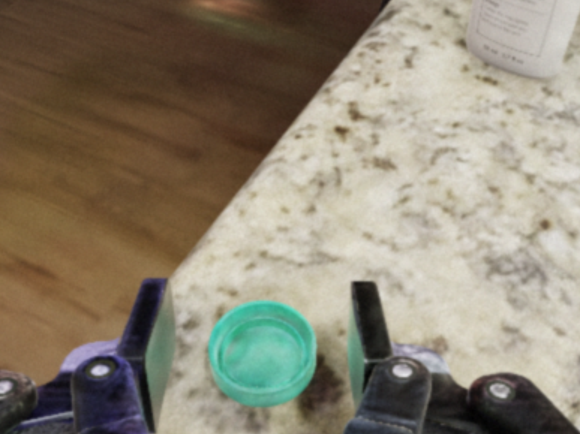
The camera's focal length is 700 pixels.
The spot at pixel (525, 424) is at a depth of 127 millimetres.
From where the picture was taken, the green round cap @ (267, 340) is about 208 millimetres away.
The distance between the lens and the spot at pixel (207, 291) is 222 millimetres.
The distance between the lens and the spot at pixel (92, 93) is 1639 millimetres.
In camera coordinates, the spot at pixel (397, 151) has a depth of 265 millimetres.
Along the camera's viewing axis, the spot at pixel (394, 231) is 238 millimetres out.
